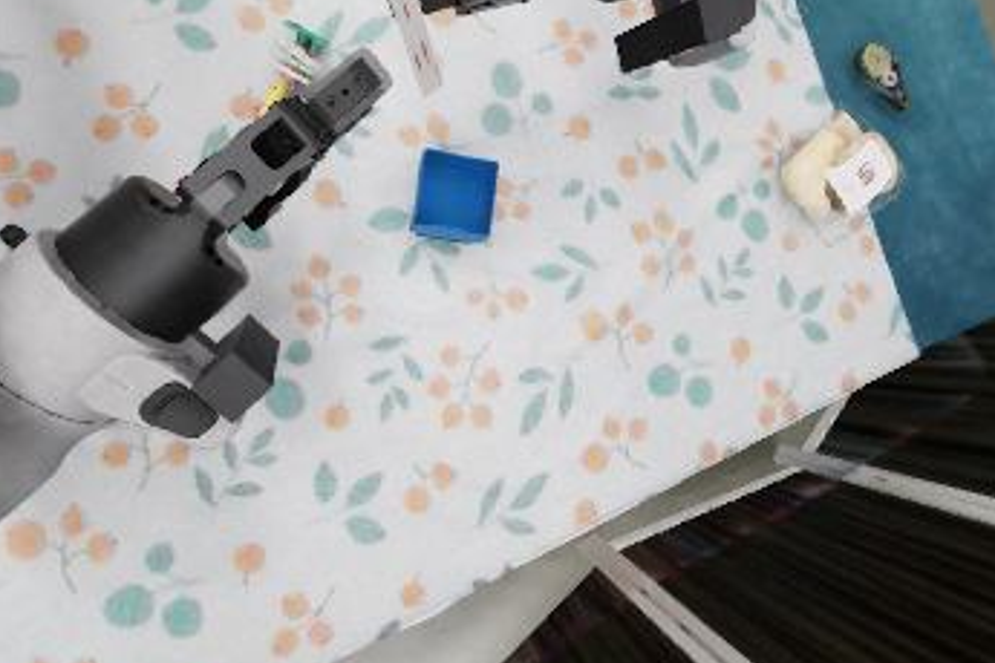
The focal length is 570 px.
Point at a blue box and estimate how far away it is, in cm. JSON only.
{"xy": [468, 203], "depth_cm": 48.7}
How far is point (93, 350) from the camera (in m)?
0.25
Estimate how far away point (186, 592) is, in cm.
43.3
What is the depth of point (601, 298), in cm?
52.8
